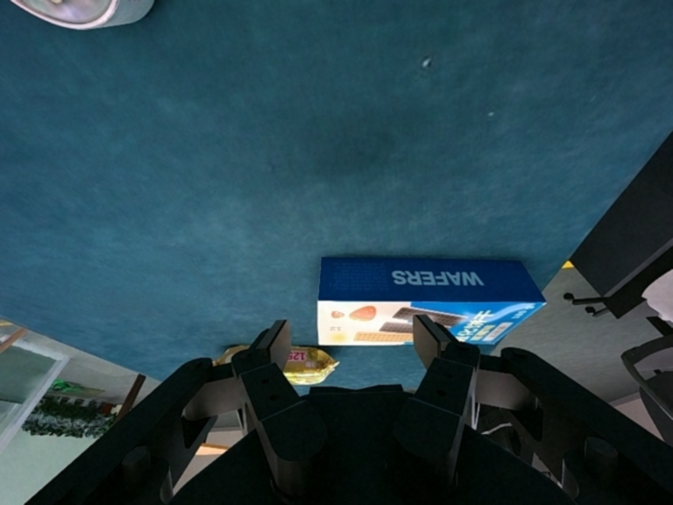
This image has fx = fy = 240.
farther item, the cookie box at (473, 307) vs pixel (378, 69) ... cookie box at (473, 307)
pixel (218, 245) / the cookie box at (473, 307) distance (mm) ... 248
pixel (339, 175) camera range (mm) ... 179
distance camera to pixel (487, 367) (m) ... 0.093
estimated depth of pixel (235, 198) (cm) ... 19.2
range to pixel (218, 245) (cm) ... 23.1
